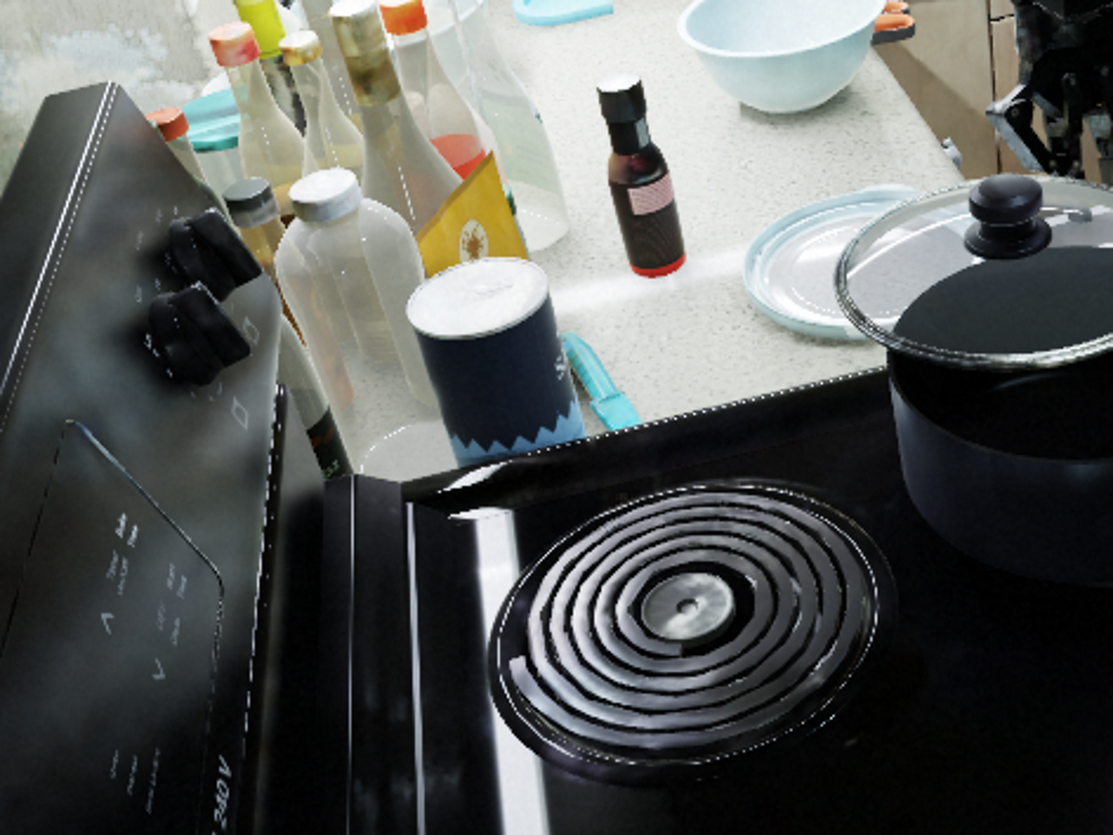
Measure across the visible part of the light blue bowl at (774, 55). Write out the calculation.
True size ≈ 16.2 cm
Opposite edges: (683, 41), (870, 41)
Size in the image = 870 - 683 = 187 px
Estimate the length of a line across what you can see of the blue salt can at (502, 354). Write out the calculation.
True size ≈ 8.3 cm
Opposite edges: (427, 374), (560, 340)
Size in the image = √((560 - 427)² + (374 - 340)²) = 137 px
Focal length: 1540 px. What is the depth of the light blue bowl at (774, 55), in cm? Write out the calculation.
Distance from the camera = focal length × true size / size in the image = 1540 × 16.2 / 187 = 133.4 cm
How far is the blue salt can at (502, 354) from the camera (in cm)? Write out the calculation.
Distance from the camera = focal length × true size / size in the image = 1540 × 8.3 / 137 = 93.3 cm
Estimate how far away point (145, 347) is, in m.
0.652
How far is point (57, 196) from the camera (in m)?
0.660
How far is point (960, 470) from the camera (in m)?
0.747
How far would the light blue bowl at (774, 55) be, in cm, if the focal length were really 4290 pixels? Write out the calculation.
Distance from the camera = focal length × true size / size in the image = 4290 × 16.2 / 187 = 371.6 cm
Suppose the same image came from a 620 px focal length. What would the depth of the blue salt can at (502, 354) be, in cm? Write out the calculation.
Distance from the camera = focal length × true size / size in the image = 620 × 8.3 / 137 = 37.6 cm
